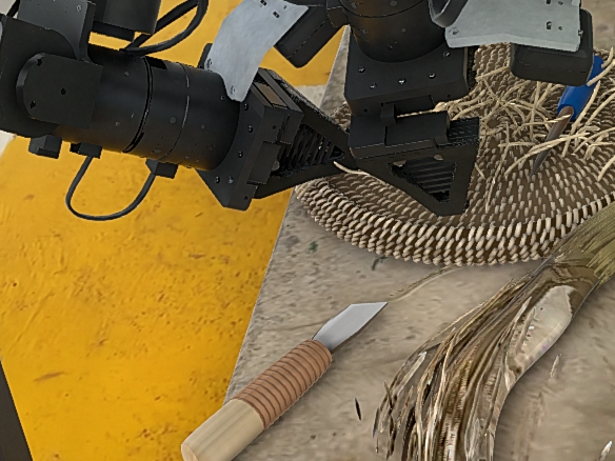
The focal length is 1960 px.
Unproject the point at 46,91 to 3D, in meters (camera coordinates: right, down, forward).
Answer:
(-0.135, -0.072, 1.017)

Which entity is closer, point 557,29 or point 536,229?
point 557,29

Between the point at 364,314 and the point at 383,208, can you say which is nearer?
the point at 364,314

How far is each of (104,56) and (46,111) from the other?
0.08m

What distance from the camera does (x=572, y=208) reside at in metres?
1.13

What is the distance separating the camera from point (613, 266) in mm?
1073

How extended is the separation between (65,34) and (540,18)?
0.832 ft

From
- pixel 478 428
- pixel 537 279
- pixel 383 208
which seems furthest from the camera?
pixel 383 208

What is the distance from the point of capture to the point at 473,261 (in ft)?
3.66

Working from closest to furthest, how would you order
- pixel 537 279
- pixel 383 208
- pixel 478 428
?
pixel 478 428 → pixel 537 279 → pixel 383 208

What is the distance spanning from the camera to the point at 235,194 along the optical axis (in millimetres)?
1105

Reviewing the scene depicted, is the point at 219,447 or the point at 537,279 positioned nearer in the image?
the point at 219,447

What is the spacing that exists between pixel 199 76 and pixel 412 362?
208 millimetres

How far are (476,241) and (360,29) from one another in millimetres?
158

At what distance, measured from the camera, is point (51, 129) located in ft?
3.40

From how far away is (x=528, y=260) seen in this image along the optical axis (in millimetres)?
1112

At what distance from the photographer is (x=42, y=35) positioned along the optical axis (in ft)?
3.33

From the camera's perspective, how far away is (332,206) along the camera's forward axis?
3.843 feet

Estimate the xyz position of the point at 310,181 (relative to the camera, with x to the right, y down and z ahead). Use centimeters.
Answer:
(0.2, -3.0, 120.0)

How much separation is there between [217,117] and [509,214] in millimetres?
177

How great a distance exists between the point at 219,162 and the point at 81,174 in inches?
3.14

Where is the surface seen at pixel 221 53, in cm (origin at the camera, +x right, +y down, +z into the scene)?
(-4.9, -10.2, 112.8)

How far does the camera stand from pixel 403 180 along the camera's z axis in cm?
105.5
